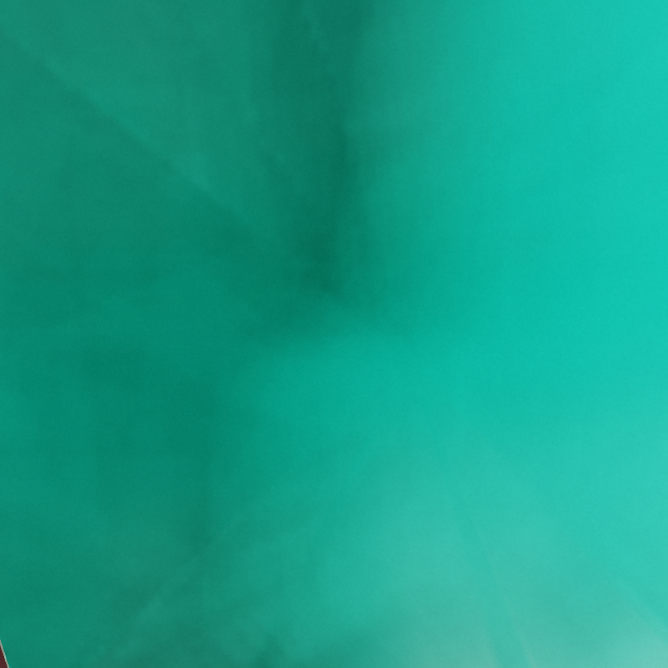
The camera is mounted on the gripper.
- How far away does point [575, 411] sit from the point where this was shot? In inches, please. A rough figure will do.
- 2 inches
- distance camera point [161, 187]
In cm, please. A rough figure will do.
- 4 centimeters
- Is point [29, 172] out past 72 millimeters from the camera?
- no
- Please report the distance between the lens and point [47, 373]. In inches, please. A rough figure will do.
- 2 inches
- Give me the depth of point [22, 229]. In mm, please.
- 42 millimeters
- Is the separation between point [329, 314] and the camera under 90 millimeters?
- yes
